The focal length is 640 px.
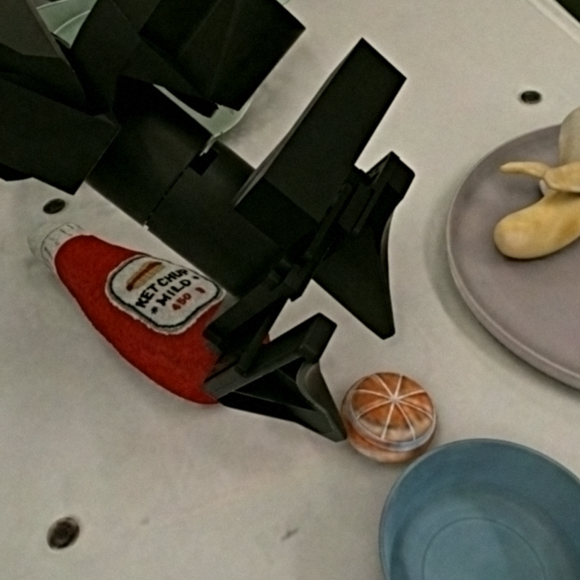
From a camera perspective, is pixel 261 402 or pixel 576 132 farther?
pixel 576 132

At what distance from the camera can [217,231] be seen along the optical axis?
293 mm

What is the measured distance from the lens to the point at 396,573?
13.68 inches

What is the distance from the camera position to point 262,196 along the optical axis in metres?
0.22

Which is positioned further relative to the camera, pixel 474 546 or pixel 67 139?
pixel 474 546

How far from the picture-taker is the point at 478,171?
1.745 ft

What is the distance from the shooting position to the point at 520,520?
361 millimetres

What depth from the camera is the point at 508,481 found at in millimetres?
358

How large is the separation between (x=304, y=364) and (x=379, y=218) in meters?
0.10

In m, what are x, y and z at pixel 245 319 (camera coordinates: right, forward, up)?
(-0.022, 0.310, -0.014)

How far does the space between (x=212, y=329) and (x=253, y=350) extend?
3.8 cm

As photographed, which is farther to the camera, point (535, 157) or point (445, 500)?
point (535, 157)

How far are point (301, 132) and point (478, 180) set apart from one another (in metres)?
0.34

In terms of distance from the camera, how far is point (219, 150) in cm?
29.9

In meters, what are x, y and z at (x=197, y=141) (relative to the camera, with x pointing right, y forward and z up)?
(-0.042, 0.293, 0.067)

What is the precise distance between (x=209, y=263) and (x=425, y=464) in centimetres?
15.7

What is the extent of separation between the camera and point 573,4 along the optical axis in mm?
1778
